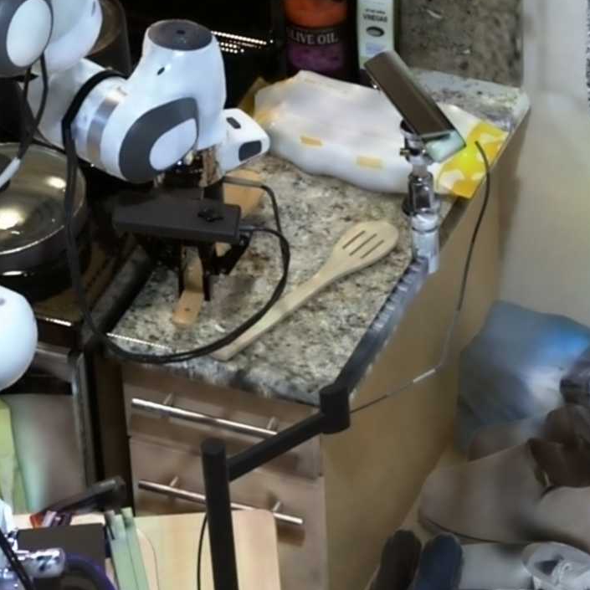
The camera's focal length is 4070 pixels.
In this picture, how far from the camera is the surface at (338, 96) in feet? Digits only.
15.7
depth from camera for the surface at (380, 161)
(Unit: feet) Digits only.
15.4
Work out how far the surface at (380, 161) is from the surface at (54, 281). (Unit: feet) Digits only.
1.4
